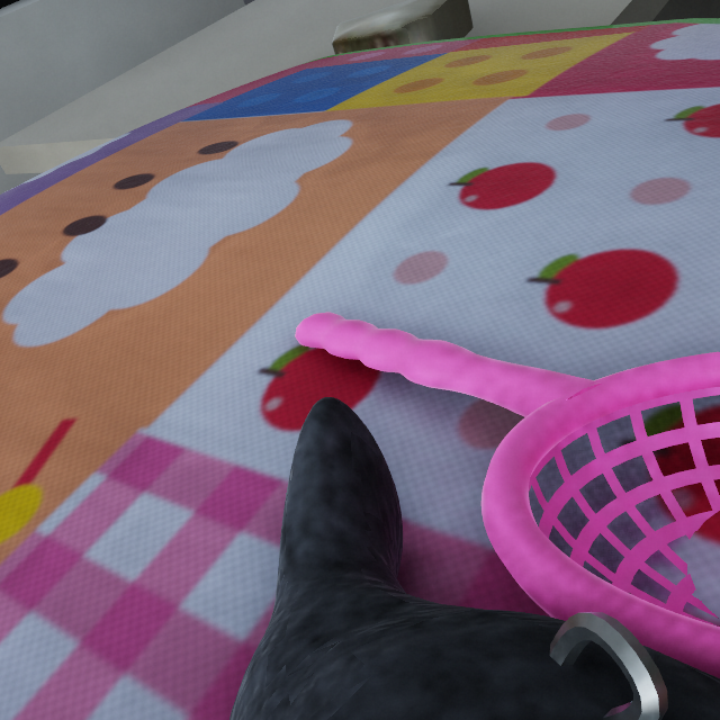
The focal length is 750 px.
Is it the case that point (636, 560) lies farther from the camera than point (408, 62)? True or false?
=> False.
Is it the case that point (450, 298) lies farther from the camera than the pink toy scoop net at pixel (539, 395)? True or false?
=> True.
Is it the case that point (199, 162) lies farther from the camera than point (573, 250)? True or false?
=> True.
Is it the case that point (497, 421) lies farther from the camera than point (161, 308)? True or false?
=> False.
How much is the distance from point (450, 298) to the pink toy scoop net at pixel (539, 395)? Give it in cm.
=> 6.7 cm.
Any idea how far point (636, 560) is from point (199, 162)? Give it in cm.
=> 26.5 cm.
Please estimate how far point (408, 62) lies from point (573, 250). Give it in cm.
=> 27.3 cm.
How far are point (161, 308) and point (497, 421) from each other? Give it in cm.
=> 11.6 cm.
